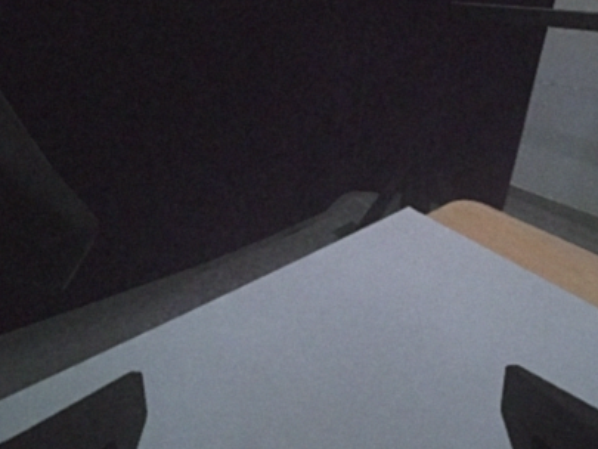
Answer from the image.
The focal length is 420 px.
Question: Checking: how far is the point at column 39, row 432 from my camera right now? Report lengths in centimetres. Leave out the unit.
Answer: 8.1

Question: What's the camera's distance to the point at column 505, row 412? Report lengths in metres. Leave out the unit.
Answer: 0.104

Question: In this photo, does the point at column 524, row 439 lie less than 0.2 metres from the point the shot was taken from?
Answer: yes

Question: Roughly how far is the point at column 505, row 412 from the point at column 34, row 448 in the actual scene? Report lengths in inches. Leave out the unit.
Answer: 3.8

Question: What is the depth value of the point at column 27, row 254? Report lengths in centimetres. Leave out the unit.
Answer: 6.3

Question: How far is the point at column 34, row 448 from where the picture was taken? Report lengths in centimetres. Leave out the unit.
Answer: 7.6

